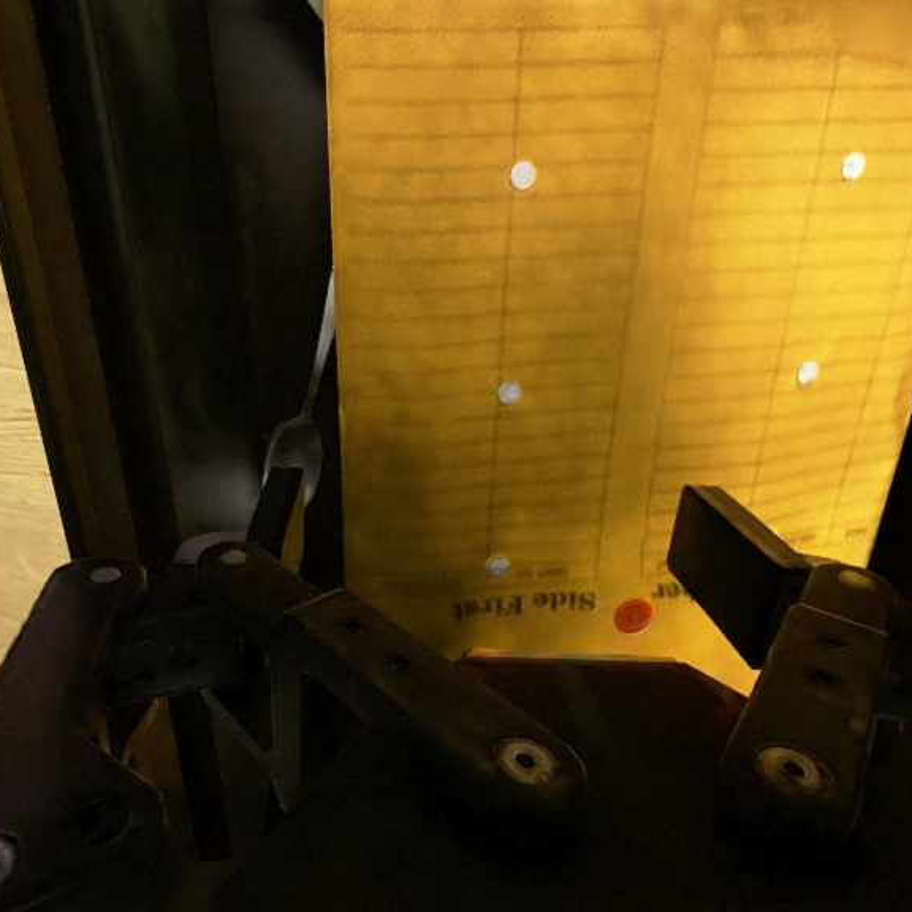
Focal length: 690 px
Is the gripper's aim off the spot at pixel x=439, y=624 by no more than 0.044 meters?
no
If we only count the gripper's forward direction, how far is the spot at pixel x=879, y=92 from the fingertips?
approx. 0.11 meters
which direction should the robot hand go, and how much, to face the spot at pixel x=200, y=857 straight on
0.09 meters to the left; 0.17 meters down
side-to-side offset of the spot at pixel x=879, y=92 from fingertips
0.15 meters to the right
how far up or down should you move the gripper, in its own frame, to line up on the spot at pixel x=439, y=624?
0.10 meters down
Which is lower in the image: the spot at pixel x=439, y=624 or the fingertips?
the spot at pixel x=439, y=624
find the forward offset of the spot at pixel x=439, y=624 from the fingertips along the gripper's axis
approx. 0.09 meters
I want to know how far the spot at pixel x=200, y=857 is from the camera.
approx. 0.26 meters
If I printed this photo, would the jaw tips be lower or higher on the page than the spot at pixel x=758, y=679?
higher
